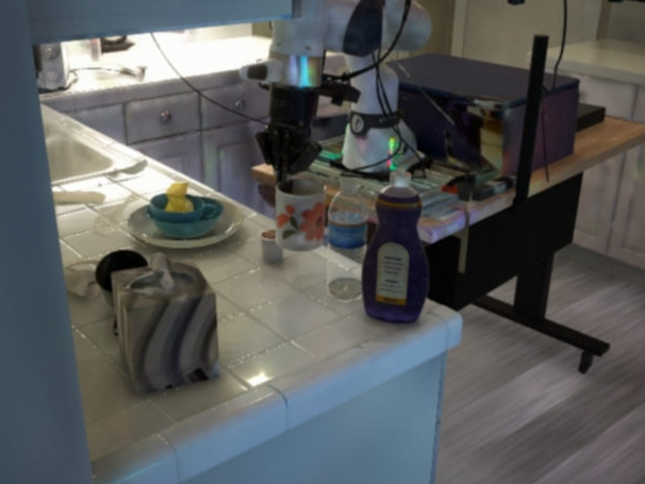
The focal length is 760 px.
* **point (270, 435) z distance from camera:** 1.0m
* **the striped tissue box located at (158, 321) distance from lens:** 0.9m
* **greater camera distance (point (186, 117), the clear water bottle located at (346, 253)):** point (186, 117)
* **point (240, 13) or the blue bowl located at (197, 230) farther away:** the blue bowl located at (197, 230)
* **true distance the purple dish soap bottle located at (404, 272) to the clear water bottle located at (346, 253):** 0.1m
